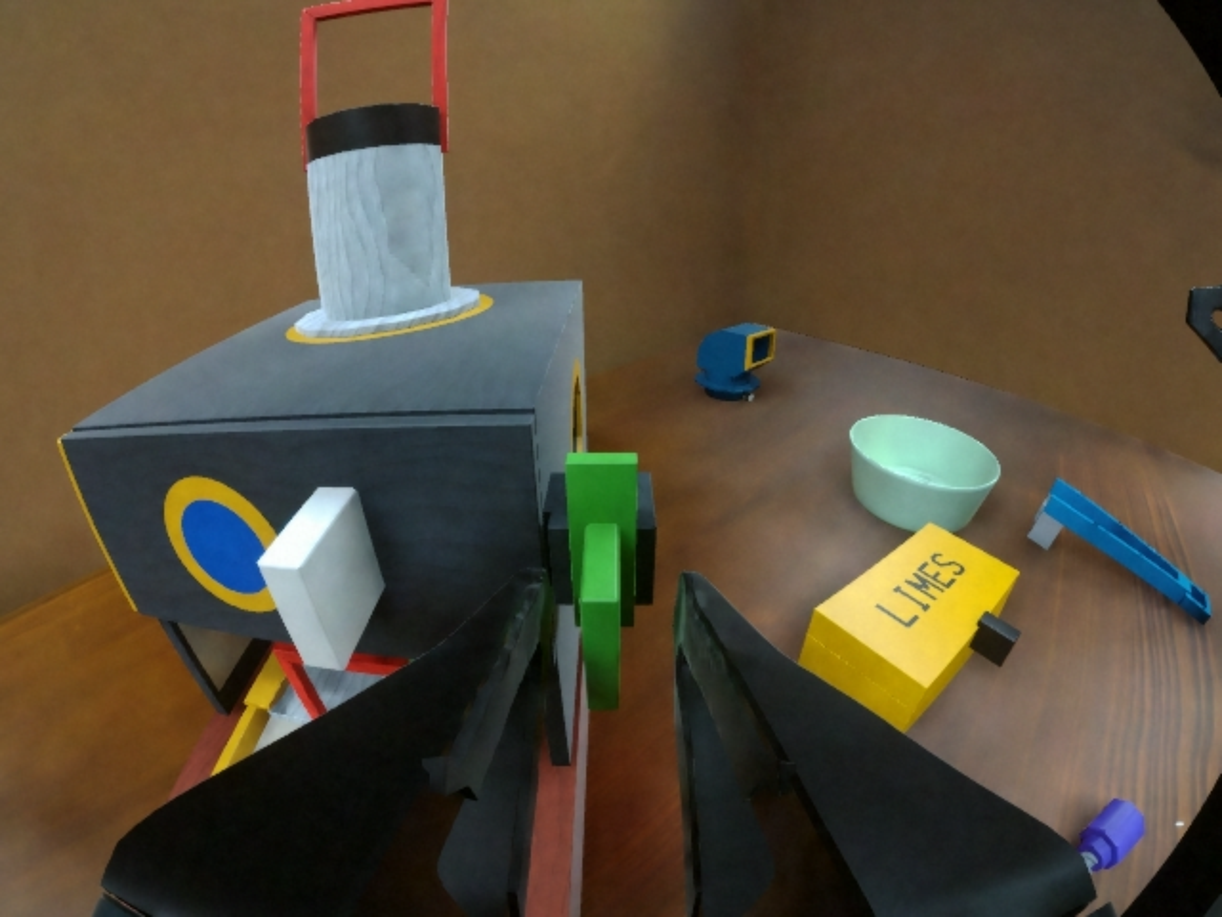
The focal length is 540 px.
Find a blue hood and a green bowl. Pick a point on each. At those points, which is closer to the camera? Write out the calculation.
Blue hood: at (734, 350), depth ≈ 52.1 cm
Green bowl: at (932, 467), depth ≈ 39.4 cm
Compare the depths: 39.4 < 52.1
Closer: green bowl
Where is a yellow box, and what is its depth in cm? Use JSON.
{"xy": [902, 612], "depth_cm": 21.7}
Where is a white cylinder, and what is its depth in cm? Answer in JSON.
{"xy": [403, 220], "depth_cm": 15.1}
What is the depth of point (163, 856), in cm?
2.0
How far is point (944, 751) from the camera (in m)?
0.19
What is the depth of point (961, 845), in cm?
2.6
